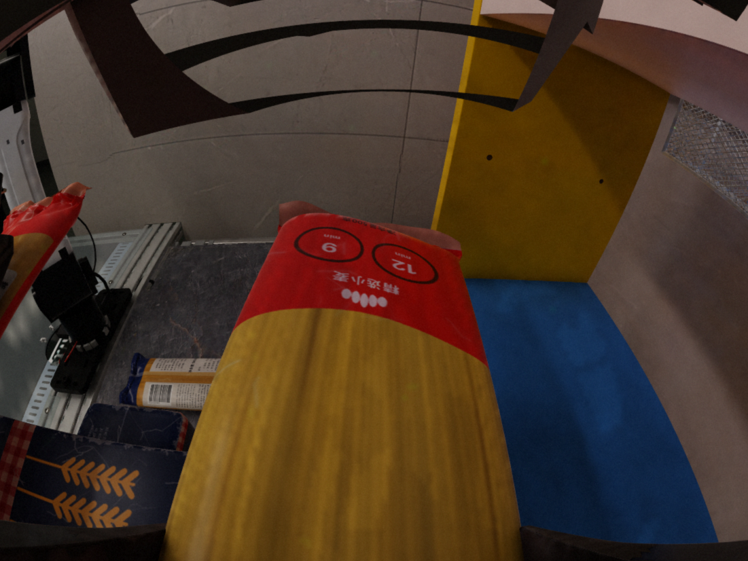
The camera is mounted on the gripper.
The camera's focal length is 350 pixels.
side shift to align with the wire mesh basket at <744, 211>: right: 29.8 cm
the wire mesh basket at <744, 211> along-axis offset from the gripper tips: 8.7 cm
